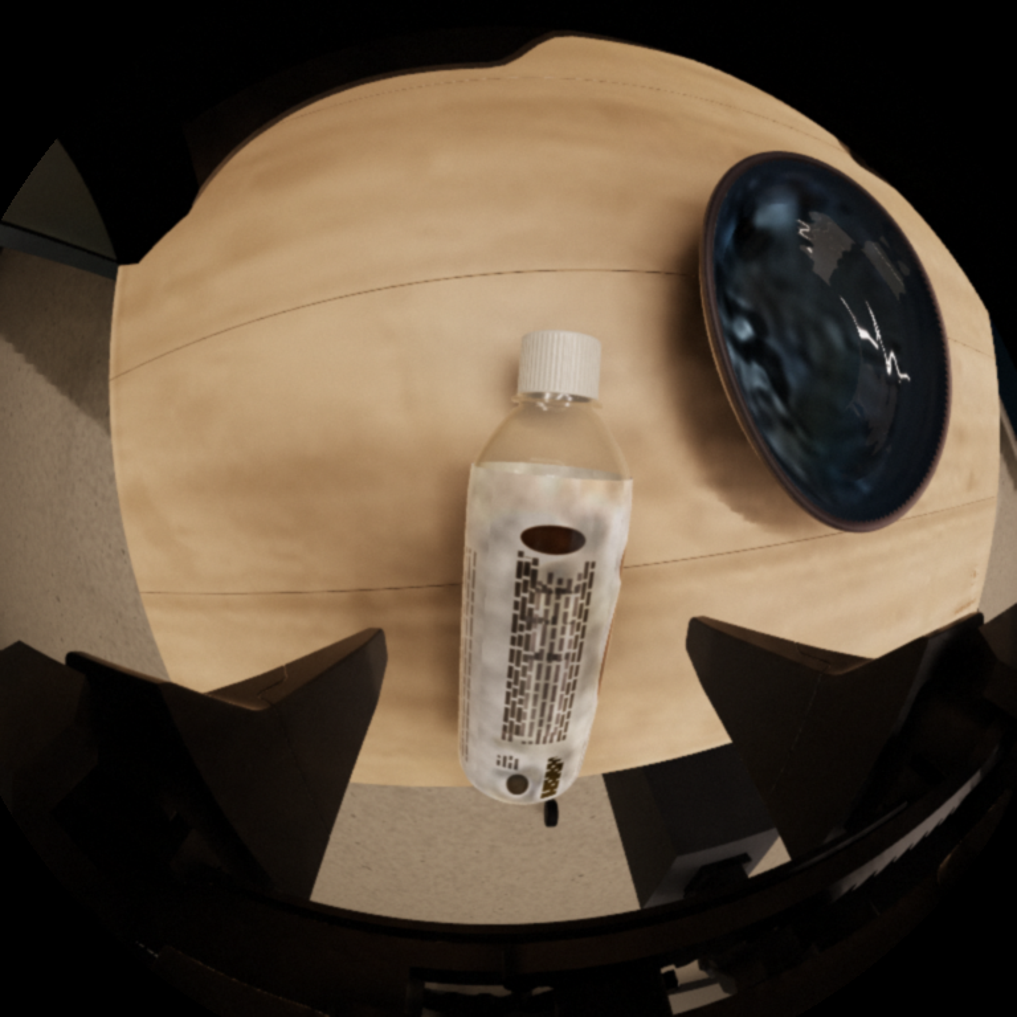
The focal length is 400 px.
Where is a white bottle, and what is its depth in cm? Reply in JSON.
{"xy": [523, 642], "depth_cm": 13.6}
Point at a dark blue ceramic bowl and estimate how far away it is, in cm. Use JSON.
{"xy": [874, 429], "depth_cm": 17.1}
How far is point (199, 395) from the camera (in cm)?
17.6
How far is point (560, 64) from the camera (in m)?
0.141
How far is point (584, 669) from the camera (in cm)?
14.2
